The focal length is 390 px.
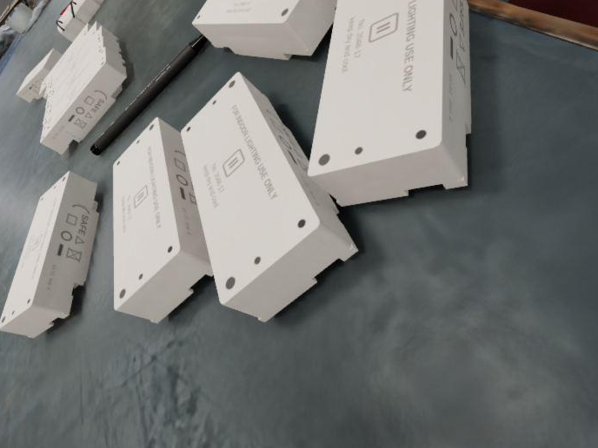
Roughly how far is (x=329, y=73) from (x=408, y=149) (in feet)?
0.150

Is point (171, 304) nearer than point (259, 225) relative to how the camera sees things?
No

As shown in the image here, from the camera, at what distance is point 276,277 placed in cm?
10.8

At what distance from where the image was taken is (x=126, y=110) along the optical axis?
0.276 m

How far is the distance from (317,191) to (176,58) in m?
0.191

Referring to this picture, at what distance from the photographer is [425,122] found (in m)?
0.092

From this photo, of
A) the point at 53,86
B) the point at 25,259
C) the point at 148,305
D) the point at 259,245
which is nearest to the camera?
the point at 259,245

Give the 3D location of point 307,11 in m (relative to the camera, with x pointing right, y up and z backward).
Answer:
(0.003, 0.087, -0.158)

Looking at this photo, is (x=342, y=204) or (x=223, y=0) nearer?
(x=342, y=204)

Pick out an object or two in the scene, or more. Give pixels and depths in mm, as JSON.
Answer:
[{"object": "wired component", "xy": [86, 7], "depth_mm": 573}, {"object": "white component", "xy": [30, 293], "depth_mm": 200}, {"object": "marked component", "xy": [96, 26], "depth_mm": 401}]

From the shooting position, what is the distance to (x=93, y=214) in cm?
24.7

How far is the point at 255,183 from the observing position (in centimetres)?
12.2

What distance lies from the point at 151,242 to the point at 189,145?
4.3 cm

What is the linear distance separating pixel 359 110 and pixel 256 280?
0.054 metres

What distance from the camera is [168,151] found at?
17.6 cm

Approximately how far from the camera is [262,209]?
11.5 centimetres

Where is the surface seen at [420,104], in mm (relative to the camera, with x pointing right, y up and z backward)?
(29, 29, -95)

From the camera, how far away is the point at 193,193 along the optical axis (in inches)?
6.64
